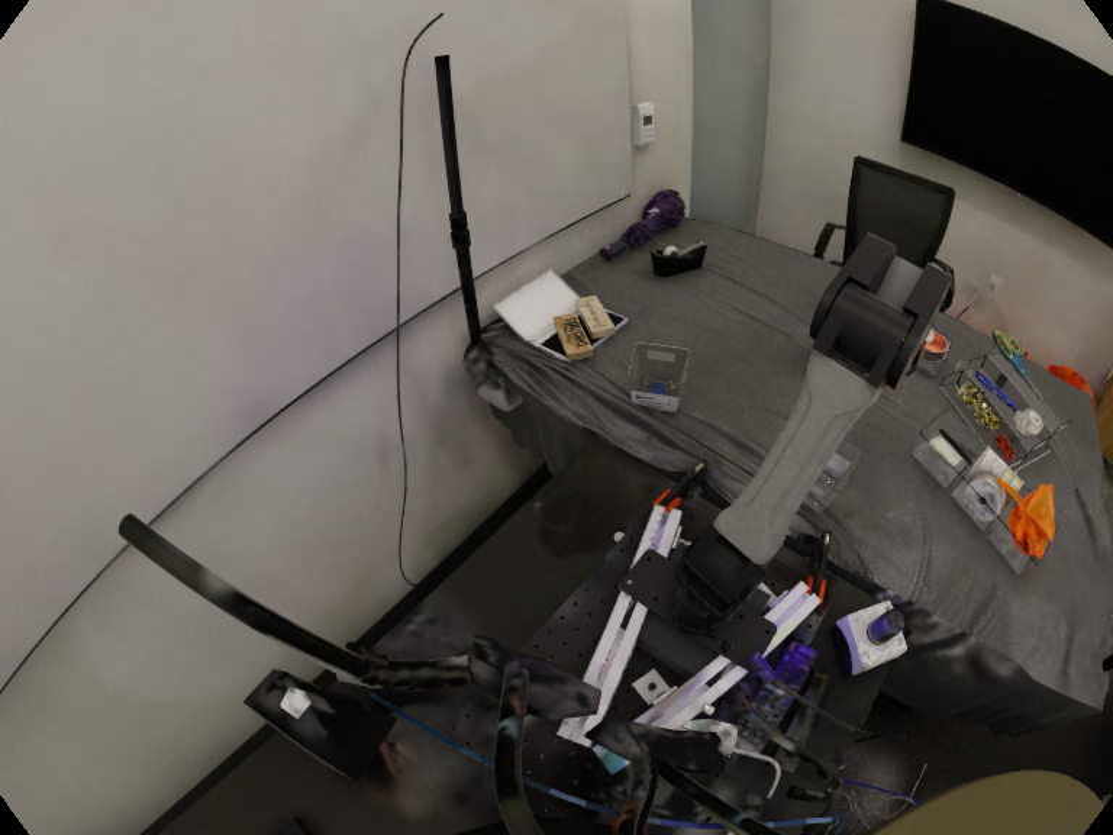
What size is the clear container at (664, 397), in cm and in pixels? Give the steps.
True size ~ 10.8 cm
Edge pixels: (626, 372), (686, 381)
Size in pixels = sqrt((686 - 626)**2 + (381 - 372)**2) = 61 px
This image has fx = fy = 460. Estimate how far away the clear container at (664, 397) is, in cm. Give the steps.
Distance = focal length * true size / size in pixels = 460 * 10.8 / 61 = 81.4 cm
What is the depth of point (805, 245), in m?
2.228
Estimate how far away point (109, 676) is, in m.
0.530
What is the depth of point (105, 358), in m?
0.431
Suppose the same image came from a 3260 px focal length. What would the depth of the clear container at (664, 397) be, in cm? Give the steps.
Distance = focal length * true size / size in pixels = 3260 * 10.8 / 61 = 577.2 cm
